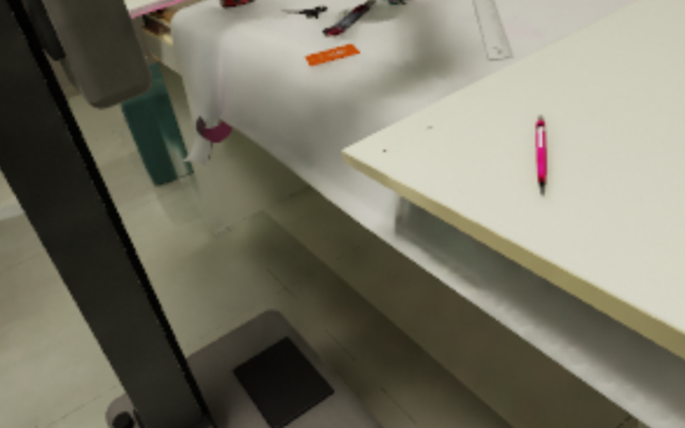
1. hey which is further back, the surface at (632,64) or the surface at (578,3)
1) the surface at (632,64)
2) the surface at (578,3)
2) the surface at (578,3)
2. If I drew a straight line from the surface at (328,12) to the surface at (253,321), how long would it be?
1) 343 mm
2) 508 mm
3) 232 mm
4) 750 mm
4) 750 mm
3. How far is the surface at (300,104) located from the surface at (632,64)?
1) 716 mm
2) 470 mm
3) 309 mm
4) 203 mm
2) 470 mm
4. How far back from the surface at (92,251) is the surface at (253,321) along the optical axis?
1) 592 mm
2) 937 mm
1) 592 mm
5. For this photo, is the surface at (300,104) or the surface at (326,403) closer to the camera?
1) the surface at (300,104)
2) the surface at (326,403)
1) the surface at (300,104)
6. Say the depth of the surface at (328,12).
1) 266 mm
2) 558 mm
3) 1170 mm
3) 1170 mm
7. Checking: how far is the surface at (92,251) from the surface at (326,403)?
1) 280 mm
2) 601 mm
2) 601 mm
